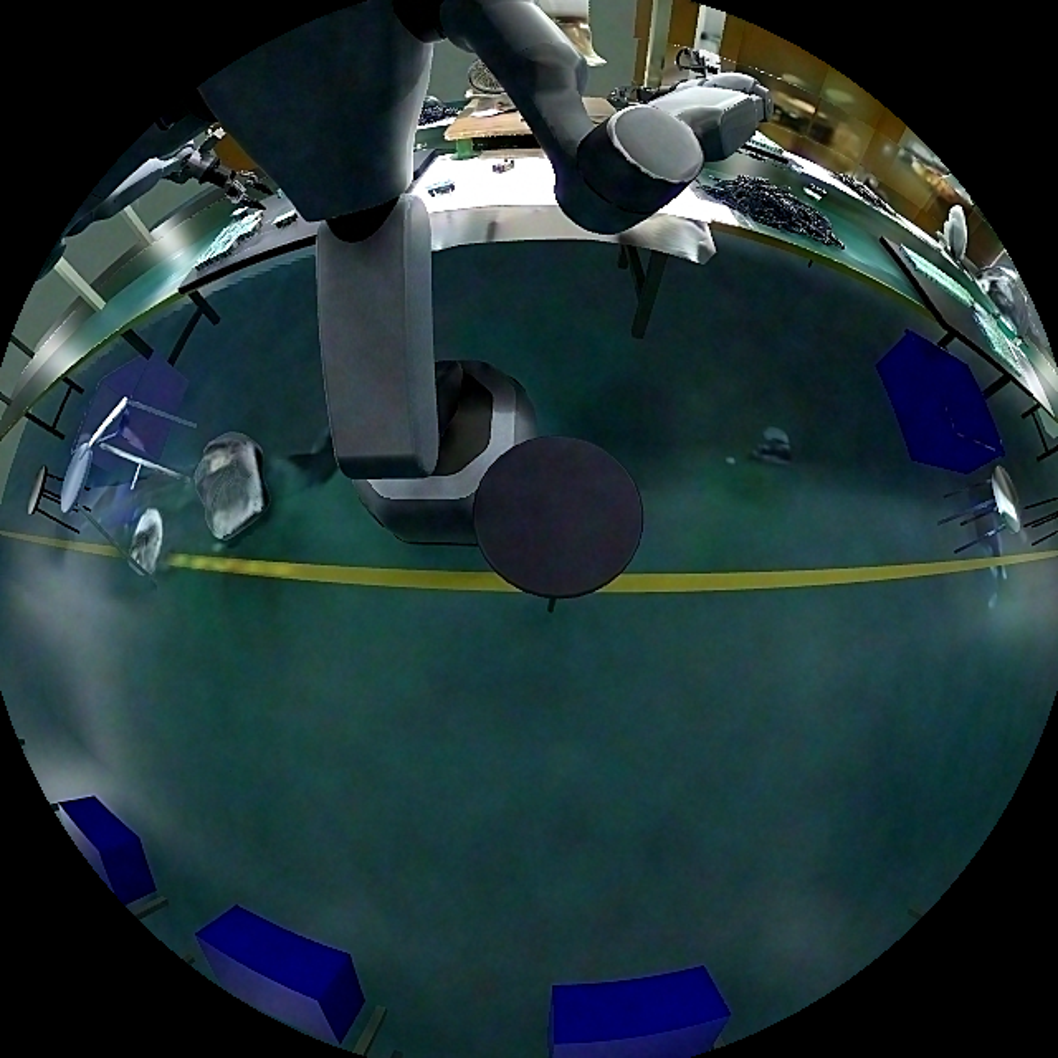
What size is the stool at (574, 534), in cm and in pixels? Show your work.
Real span ~ 31.2 cm
Opposite edges: (498, 458), (617, 576)
Apparent span = sqrt((617 - 498)**2 + (576 - 458)**2) = 168 px
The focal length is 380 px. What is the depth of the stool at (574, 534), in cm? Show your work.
Depth = focal length * real span / apparent span = 380 * 31.2 / 168 = 70.6 cm
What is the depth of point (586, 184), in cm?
21.1
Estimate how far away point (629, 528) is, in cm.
67.6
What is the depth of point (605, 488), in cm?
69.7
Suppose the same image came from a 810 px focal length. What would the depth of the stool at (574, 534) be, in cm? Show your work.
Depth = focal length * real span / apparent span = 810 * 31.2 / 168 = 150.4 cm
